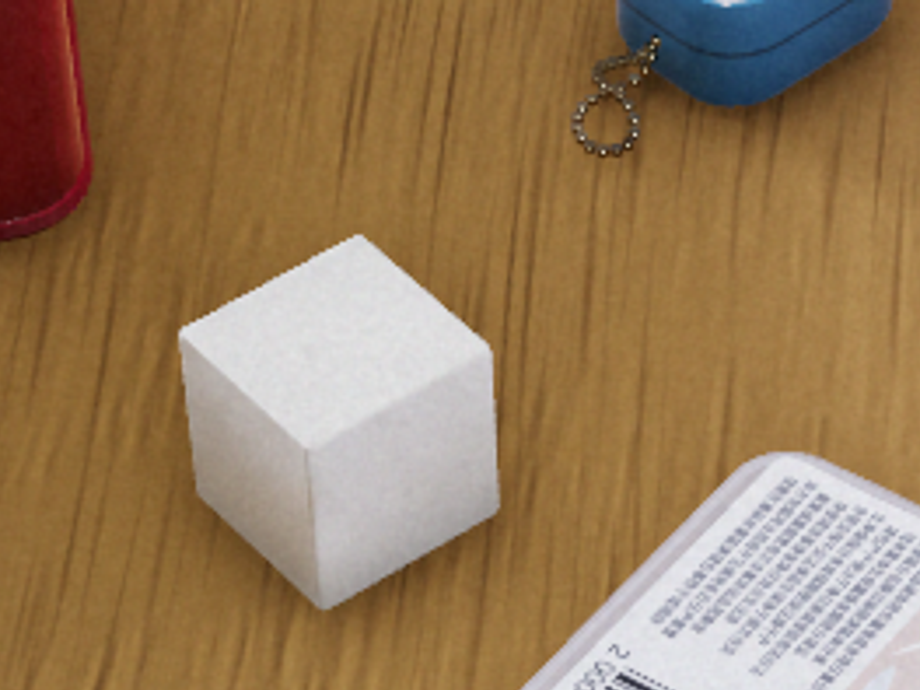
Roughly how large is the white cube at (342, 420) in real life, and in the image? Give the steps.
Physical size ≈ 4.3 cm
Edges: (264, 283), (420, 556)
Apparent size = √((420 - 264)² + (556 - 283)²) = 314 px
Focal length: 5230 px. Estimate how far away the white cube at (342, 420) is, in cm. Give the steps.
Distance = focal length · physical size / apparent size = 5230 · 4.3 / 314 = 71.6 cm
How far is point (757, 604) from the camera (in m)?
0.668
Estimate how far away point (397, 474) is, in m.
0.707
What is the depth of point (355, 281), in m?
0.713
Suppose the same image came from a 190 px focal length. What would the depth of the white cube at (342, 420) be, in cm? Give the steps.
Distance = focal length · physical size / apparent size = 190 · 4.3 / 314 = 2.6 cm
